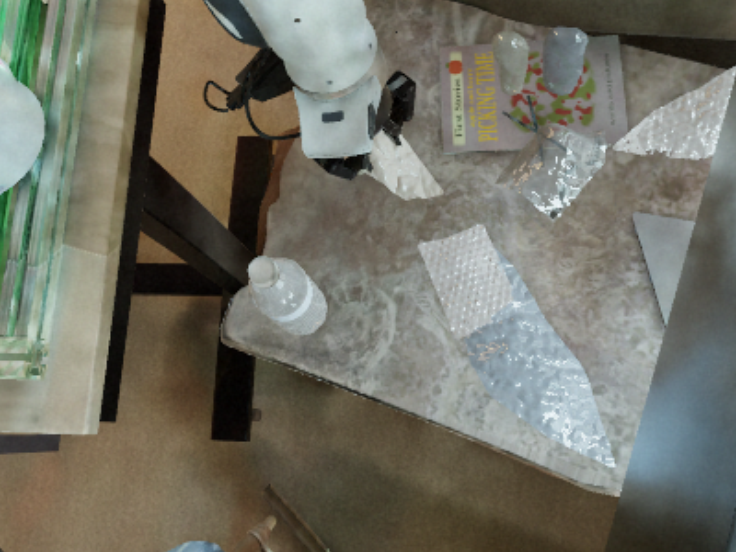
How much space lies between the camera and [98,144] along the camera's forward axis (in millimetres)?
765

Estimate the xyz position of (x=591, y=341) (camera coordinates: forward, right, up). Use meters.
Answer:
(0.806, 0.262, -0.077)

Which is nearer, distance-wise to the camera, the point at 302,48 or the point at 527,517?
the point at 302,48

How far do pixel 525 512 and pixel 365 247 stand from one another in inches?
28.52

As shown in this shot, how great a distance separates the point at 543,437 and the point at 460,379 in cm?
11.3

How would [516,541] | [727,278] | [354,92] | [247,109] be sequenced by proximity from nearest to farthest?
[727,278], [354,92], [247,109], [516,541]

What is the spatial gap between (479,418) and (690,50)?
0.779 meters

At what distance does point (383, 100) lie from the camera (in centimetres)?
68.3

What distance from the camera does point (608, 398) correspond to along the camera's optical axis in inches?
31.05

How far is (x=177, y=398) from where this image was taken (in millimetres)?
1433

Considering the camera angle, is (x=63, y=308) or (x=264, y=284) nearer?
(x=264, y=284)

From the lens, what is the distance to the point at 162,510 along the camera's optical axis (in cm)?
138.1

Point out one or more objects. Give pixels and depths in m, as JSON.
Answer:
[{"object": "clear water bottle", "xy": [304, 306], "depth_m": 0.733}]

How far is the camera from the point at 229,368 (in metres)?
1.304

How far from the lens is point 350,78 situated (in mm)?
601

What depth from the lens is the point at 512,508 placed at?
4.296 ft

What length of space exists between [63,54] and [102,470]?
0.960 metres

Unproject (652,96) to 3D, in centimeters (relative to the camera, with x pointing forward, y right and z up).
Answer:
(86.9, 35.9, 22.7)
